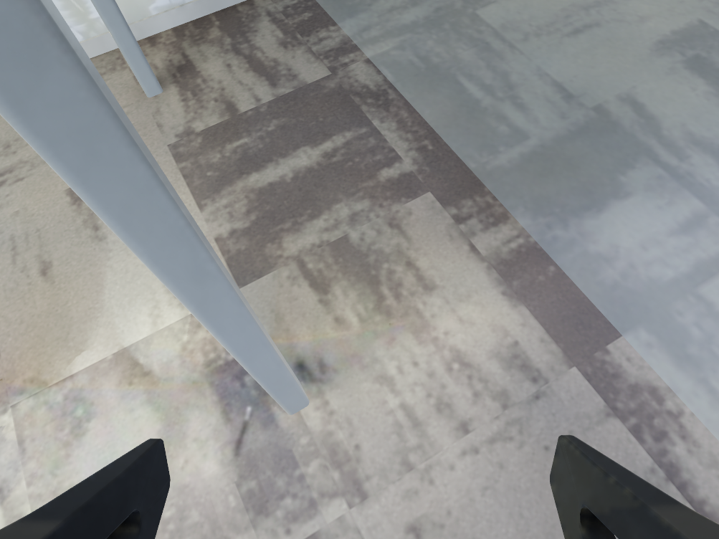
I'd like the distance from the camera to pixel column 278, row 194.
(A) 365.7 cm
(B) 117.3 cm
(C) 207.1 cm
B
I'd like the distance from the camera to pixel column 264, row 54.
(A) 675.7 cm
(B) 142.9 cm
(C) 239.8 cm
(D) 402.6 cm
B
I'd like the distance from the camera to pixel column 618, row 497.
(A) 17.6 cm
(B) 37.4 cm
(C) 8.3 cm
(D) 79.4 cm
C
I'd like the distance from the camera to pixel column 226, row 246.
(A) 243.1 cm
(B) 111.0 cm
B
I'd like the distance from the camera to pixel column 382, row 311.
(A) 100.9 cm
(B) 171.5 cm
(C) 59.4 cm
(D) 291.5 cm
A
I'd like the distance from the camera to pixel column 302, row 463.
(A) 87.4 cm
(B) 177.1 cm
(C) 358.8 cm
A
